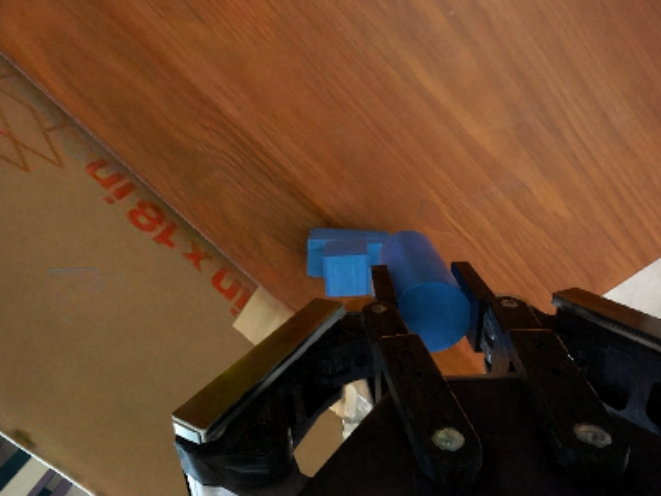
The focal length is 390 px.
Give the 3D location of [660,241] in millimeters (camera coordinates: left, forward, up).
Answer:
(-249, 289, 5)

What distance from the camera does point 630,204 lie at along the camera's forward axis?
0.281m

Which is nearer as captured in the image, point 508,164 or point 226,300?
point 508,164

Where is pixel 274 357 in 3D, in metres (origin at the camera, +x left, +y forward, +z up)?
(0.014, 0.098, -0.027)

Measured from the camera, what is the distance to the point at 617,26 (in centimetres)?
24.2

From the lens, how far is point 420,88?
0.262 meters

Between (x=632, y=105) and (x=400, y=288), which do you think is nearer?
(x=400, y=288)

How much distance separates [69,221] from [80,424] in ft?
0.429

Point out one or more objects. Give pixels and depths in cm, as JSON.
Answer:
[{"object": "blue cube", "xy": [355, 272], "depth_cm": 25.0}]

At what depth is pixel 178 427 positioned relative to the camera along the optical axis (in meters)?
0.079

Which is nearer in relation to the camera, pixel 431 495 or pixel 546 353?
pixel 431 495

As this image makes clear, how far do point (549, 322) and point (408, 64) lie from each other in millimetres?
200

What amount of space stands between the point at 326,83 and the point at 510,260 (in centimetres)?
19.3

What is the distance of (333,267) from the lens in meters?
0.249

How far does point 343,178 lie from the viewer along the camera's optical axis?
0.287m

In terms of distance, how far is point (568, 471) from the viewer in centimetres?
6.9

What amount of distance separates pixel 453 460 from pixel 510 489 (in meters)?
0.011

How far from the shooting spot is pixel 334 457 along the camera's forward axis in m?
0.078
